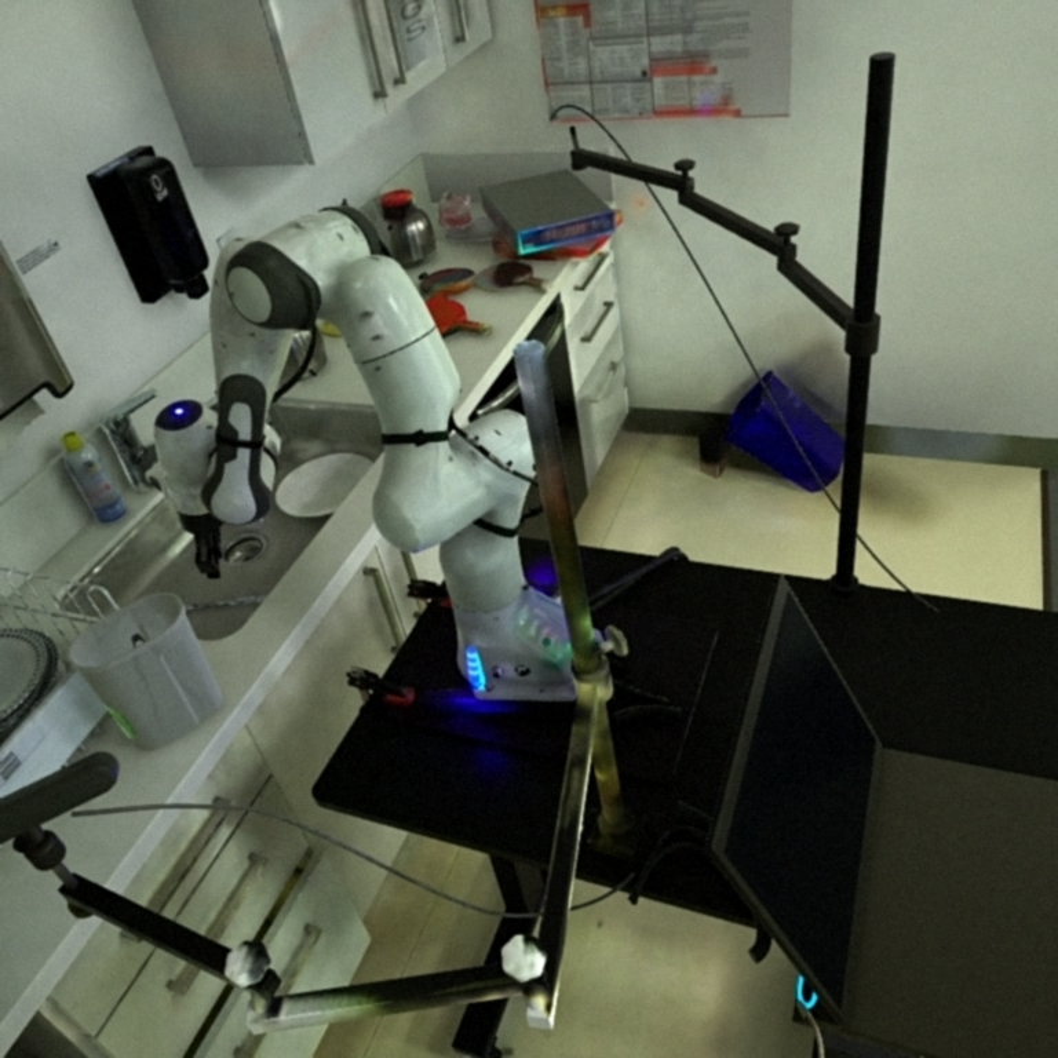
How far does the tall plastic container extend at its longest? 0.7 ft
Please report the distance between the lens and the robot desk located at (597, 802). 4.2 ft
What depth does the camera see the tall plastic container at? 4.6 ft
